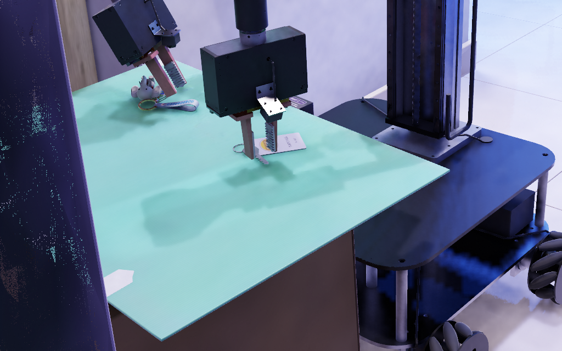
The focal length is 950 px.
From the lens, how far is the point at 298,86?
1.317 meters

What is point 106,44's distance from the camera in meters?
2.199

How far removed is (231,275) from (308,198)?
193mm

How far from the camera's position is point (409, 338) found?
1751 millimetres

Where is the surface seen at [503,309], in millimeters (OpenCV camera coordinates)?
(479, 289, 2039)

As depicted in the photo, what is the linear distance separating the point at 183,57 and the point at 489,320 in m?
0.915

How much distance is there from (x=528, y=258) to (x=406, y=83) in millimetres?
459

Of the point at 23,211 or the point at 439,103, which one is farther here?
the point at 439,103

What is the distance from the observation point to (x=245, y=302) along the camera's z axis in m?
1.310

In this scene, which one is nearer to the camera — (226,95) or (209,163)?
(226,95)

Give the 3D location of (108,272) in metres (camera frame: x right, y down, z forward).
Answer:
(-0.209, 0.118, 1.151)

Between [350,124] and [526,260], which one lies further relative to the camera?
[350,124]

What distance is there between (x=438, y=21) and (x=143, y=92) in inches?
25.29

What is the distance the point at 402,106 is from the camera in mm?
2075

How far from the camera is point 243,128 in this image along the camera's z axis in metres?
1.328

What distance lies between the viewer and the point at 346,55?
8.857ft

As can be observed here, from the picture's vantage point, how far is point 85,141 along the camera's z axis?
57.70 inches
